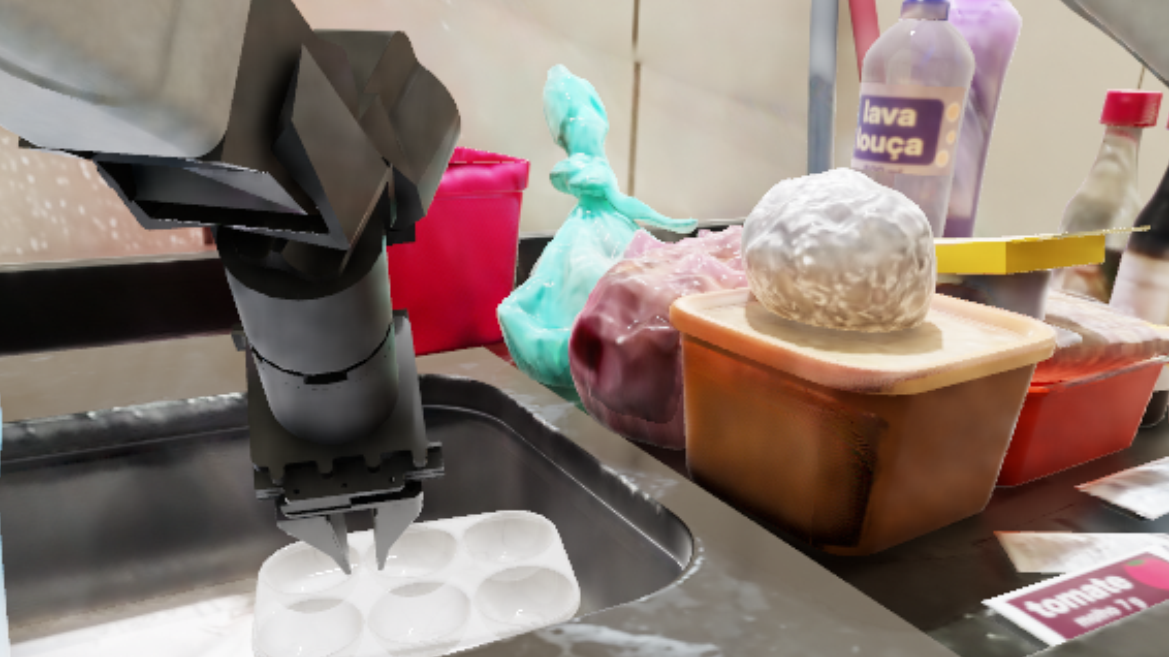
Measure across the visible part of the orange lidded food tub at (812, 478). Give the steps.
Real size ~ 13.8 cm
Opposite edges: (685, 437), (1001, 465)
Apparent size = sqrt((1001 - 685)**2 + (465 - 437)**2) = 317 px
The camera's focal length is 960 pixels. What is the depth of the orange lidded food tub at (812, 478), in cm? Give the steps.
Distance = focal length * real size / apparent size = 960 * 13.8 / 317 = 41.8 cm
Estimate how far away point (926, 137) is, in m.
0.563
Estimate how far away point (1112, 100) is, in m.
0.535
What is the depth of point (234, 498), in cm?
57.6
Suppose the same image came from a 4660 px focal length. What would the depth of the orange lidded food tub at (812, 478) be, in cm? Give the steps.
Distance = focal length * real size / apparent size = 4660 * 13.8 / 317 = 202.9 cm
